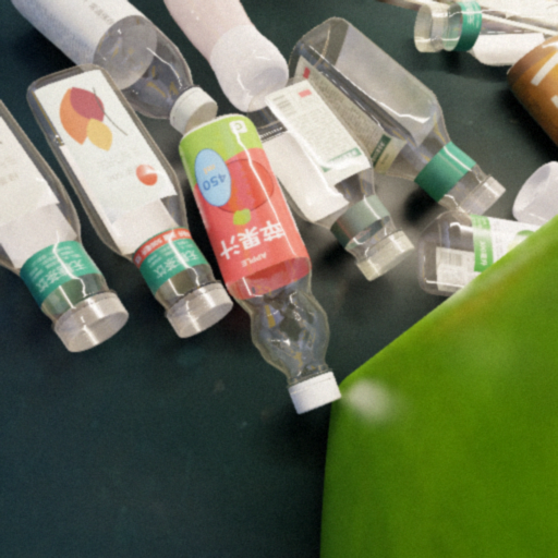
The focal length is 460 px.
Which is closer: the spot at (x=379, y=166), the plastic bottle at (x=296, y=326)?
Answer: The plastic bottle at (x=296, y=326).
Which is closer: the spot at (x=477, y=433), the spot at (x=142, y=331)?
Answer: The spot at (x=477, y=433).
Compute the depth of the spot at (x=314, y=124) in camera coordinates. In millimeters, please.
Answer: 330mm.
Tell me how far into the scene the spot at (x=229, y=214) sits, measured from the camera. In millimeters, please.
Answer: 295mm.
Say the depth of the spot at (x=133, y=366). In millimeters, please.
Answer: 307mm.
